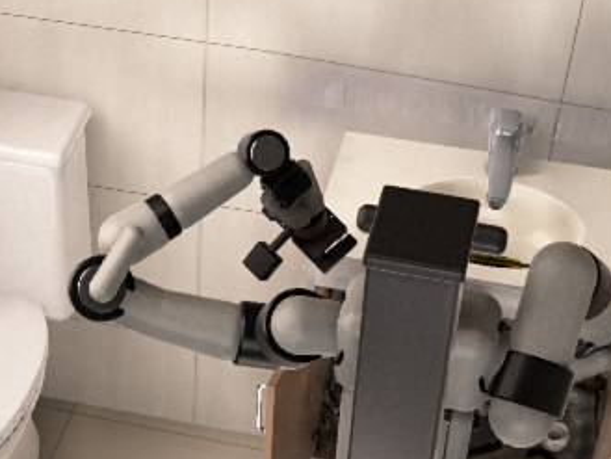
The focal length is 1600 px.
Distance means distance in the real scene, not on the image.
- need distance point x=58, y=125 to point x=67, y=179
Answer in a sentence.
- Going straight from point x=58, y=125 to point x=67, y=179 covers 9 centimetres.
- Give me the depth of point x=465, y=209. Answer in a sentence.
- Along the camera's viewing axis, point x=465, y=209 is 177 centimetres out.
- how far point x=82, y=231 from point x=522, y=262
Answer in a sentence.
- From point x=82, y=231 to point x=522, y=262 it is 78 centimetres.
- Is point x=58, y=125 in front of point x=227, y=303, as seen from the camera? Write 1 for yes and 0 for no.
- 0
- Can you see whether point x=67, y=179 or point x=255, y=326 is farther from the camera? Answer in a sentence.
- Checking point x=67, y=179 against point x=255, y=326, the farther from the camera turns out to be point x=67, y=179.
